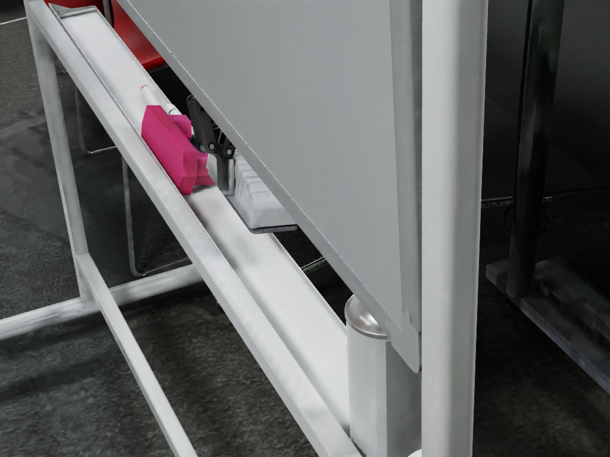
Operator: How far away does the surface at 81,75 sit from the point where this was shot in meters?
Robot: 1.56
Operator: The surface at 329,18 or the chair at 81,143: which one is farther away from the camera?
Robot: chair at 81,143
Operator: Say which is nearer to the lens: the surface at 265,354 or the surface at 506,321.
Robot: surface at 265,354
Operator: How far away from the viewer does the surface at 525,401 sit in meters?
Robot: 1.97
Operator: If you measured straight from the surface at 126,187 to the chair at 81,143 with a ruler, what would you get in meters?
Robot: 0.57
Operator: camera to the surface at 255,389 distance pls
Give it in meters.
Robot: 2.04
